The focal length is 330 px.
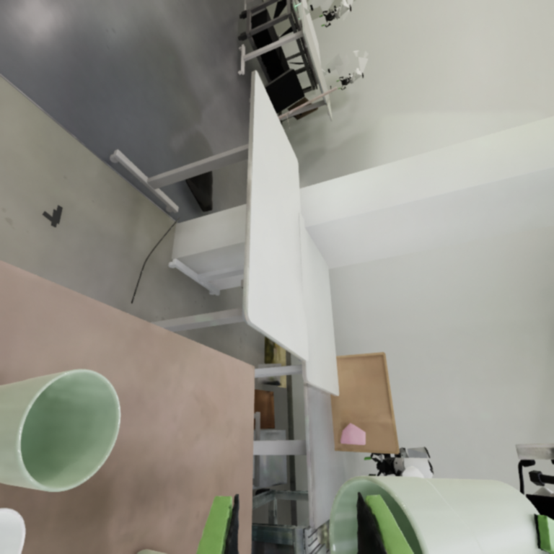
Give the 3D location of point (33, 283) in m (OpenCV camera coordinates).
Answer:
(-0.301, 0.008, 0.412)

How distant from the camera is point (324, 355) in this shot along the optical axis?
5.677ft

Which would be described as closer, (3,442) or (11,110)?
(3,442)

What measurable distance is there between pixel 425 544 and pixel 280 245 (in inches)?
47.96

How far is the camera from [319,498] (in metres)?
1.48

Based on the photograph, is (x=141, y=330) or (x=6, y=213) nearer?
(x=141, y=330)

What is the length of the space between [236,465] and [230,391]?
16.2cm

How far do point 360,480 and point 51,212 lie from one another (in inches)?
64.03

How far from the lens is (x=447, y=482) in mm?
258

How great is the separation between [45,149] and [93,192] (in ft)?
0.86

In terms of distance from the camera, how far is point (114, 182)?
70.81 inches

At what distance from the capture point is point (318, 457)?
1.57 m

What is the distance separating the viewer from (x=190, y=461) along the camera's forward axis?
0.62 m

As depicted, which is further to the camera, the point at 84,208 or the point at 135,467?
the point at 84,208

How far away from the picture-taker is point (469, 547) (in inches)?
8.16

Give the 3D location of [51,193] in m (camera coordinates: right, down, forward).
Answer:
(-0.977, -0.361, 1.444)

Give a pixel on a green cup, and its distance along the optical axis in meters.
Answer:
(71, 423), 0.318 meters

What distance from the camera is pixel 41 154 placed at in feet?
4.70
